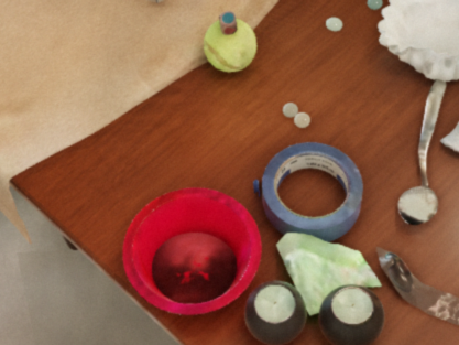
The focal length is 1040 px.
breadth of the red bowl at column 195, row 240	6 inches
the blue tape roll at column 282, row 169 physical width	4 inches
